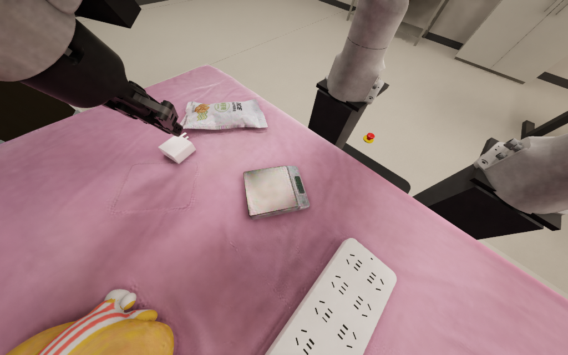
width of the white snack bag at (x=246, y=115)?
Options: 23.2 cm | 13.0 cm | 4.0 cm | 7.2 cm
7.2 cm
Verify: width of the digital kitchen scale at (x=267, y=188) > 5 cm?
Options: Yes | No
Yes
The white power adapter at (x=179, y=144) — how wide is it in reality?
Options: 3.3 cm | 5.8 cm
5.8 cm
